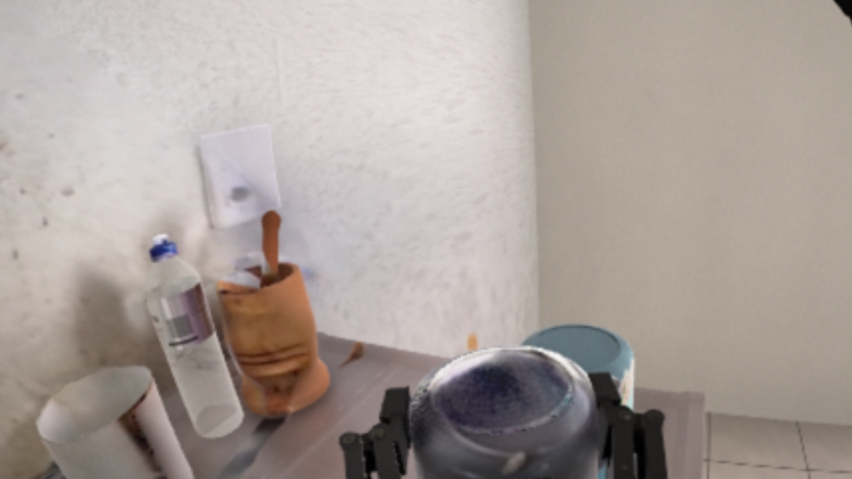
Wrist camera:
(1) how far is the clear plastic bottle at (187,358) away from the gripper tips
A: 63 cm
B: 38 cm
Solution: B
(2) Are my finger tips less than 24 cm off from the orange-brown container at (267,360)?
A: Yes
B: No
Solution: B
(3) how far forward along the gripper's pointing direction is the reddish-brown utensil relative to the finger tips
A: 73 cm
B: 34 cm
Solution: B
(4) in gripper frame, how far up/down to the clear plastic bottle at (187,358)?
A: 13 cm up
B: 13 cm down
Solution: B
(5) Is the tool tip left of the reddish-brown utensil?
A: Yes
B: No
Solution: B
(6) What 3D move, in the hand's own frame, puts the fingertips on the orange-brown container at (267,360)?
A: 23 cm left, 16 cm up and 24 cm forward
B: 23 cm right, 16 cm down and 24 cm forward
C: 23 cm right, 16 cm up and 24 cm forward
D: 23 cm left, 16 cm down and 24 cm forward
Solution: D
